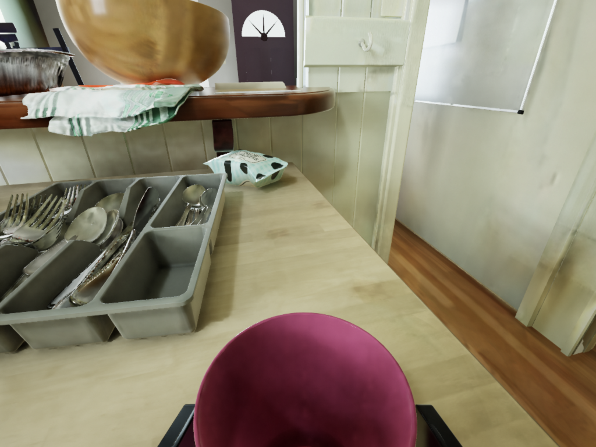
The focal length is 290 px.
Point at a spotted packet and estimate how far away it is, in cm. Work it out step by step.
Position in the image: (250, 162)
Edge pixels: (208, 161), (281, 176)
Apparent span = √((281 - 208)² + (176 - 161)²) = 75 px
Real span ≈ 13.8 cm
Distance from the camera = focal length × real span / apparent span = 290 × 13.8 / 75 = 53.4 cm
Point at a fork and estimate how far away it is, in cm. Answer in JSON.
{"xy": [33, 234], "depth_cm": 33.2}
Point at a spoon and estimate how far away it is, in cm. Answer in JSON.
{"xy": [196, 191], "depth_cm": 46.4}
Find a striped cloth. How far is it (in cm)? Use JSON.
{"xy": [93, 112], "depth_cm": 43.8}
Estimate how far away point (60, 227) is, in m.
0.349
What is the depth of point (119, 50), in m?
0.456
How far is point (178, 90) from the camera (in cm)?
47.6
